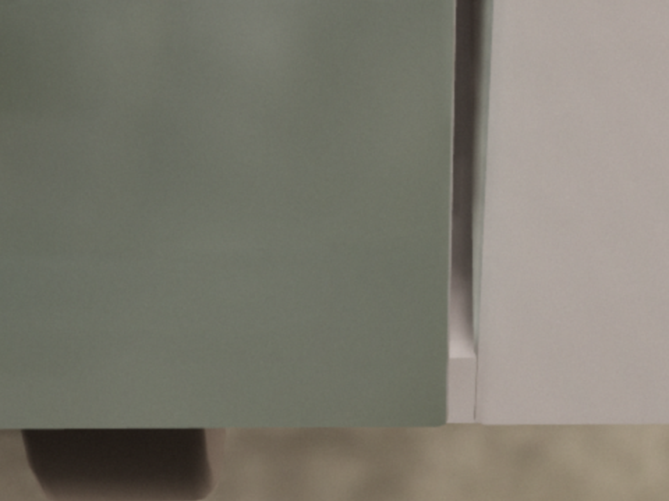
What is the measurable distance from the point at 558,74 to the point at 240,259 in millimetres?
47

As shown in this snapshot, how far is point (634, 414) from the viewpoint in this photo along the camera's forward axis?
0.45m

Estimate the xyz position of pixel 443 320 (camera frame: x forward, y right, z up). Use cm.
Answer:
(38.3, 1.4, -0.9)

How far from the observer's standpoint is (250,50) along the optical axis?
312 millimetres

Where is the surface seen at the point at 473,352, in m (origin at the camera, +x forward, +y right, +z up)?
(0.430, 0.019, -0.014)

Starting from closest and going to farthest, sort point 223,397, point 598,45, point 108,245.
point 598,45 < point 108,245 < point 223,397

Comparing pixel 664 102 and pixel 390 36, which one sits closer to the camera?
pixel 390 36

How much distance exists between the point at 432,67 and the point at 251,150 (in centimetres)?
2.9

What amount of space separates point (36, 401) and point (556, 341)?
0.234 feet

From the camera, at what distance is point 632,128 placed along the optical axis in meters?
0.35

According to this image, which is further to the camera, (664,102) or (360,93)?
(664,102)

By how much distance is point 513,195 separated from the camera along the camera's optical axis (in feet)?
1.23

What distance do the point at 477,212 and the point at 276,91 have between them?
0.262ft

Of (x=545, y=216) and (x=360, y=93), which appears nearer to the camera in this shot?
(x=360, y=93)

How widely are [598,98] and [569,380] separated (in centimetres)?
9.4

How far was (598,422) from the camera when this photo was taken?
1.482 ft

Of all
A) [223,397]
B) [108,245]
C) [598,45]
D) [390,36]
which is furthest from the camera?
[223,397]

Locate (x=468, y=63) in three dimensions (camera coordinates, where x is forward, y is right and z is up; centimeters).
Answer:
(44.7, 2.0, 2.7)

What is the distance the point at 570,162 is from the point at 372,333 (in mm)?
39

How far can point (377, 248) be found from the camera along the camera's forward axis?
36.1 cm

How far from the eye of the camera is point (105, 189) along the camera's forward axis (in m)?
0.34

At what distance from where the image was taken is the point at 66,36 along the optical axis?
0.31m

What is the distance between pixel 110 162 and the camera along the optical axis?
33.8 centimetres
